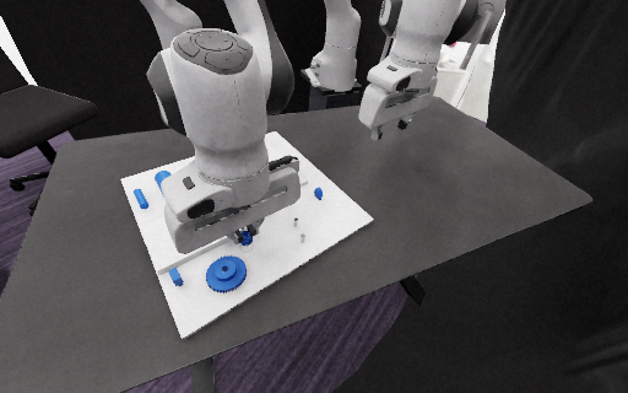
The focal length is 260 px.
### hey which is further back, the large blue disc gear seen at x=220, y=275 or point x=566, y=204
point x=566, y=204

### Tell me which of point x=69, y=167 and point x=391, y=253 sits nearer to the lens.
point x=391, y=253

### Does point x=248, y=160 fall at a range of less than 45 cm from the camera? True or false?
True.

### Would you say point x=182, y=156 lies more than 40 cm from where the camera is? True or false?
True.

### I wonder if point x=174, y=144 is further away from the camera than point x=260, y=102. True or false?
True.

